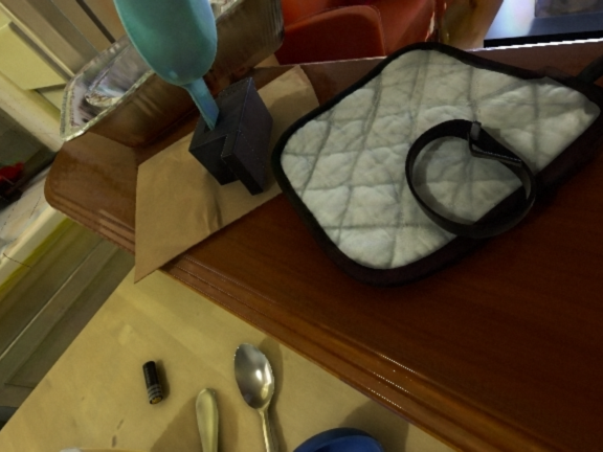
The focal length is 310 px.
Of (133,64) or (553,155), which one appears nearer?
(553,155)

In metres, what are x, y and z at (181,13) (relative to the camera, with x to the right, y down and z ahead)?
(-0.065, -0.116, 0.172)

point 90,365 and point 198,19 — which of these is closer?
point 198,19

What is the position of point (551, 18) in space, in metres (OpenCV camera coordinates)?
(0.999, -0.830, 1.189)

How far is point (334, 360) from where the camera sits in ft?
0.532

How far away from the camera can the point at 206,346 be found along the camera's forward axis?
1.252 ft

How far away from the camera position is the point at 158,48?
17.5 centimetres

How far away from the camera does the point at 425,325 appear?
5.76 inches

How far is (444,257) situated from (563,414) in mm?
71

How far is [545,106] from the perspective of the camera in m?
0.158

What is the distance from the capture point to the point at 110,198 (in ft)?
1.163

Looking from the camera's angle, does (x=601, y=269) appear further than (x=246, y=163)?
No

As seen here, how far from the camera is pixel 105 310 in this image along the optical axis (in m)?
0.497

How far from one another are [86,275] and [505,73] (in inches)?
38.42

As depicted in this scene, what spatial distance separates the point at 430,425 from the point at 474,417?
19mm

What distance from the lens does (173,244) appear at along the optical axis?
10.04 inches

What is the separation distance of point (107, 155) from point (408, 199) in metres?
0.421
